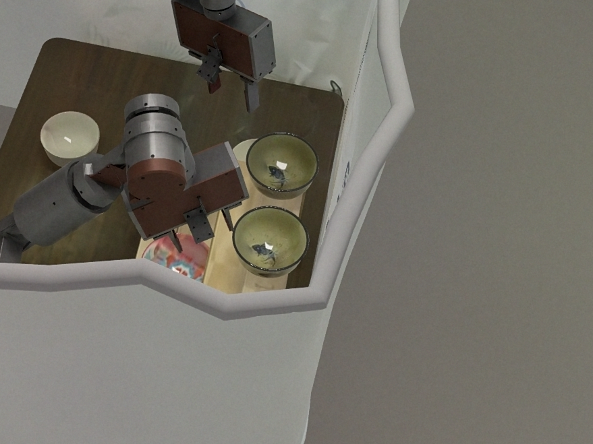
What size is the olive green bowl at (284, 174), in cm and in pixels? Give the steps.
Actual span ≈ 11.3 cm
Opposite edges: (246, 166), (318, 166)
Apparent span = 318 − 246 = 72 px
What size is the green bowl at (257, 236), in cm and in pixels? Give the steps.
Actual span ≈ 11.5 cm
Opposite edges: (236, 252), (306, 229)
Apparent span = √((306 − 236)² + (252 − 229)²) = 74 px
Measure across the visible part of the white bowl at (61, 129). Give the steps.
Actual span ≈ 10.5 cm
Opposite edges: (43, 146), (97, 125)
Apparent span = √((97 − 43)² + (146 − 125)²) = 58 px
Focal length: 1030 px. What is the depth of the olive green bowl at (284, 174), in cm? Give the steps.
Depth = focal length × actual span / apparent span = 1030 × 11.3 / 72 = 161.7 cm
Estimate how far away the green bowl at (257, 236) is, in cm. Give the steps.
Depth = focal length × actual span / apparent span = 1030 × 11.5 / 74 = 160.1 cm
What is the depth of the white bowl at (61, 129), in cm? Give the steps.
Depth = focal length × actual span / apparent span = 1030 × 10.5 / 58 = 186.5 cm
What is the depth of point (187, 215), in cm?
134.2
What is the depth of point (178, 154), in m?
1.133
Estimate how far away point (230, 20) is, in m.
1.436
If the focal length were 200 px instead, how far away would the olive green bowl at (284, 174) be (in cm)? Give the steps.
Depth = focal length × actual span / apparent span = 200 × 11.3 / 72 = 31.4 cm
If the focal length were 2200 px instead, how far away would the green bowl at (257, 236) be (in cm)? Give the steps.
Depth = focal length × actual span / apparent span = 2200 × 11.5 / 74 = 341.9 cm
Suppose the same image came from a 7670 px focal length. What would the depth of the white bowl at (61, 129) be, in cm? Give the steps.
Depth = focal length × actual span / apparent span = 7670 × 10.5 / 58 = 1388.5 cm
